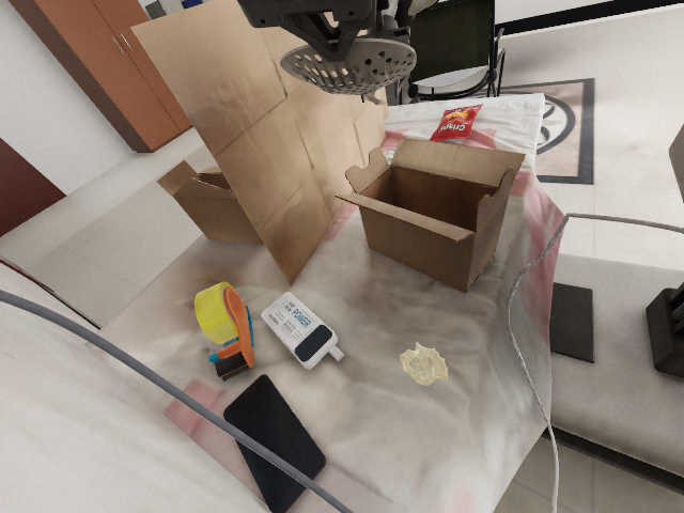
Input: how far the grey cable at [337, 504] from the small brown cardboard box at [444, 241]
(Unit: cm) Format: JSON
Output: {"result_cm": 33.0}
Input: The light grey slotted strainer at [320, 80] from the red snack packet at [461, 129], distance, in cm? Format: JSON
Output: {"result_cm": 64.6}
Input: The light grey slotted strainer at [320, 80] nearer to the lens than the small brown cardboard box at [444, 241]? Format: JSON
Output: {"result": true}
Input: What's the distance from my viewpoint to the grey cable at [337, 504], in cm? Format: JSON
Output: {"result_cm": 25.1}
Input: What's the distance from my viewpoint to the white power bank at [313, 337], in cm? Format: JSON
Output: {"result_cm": 44.7}
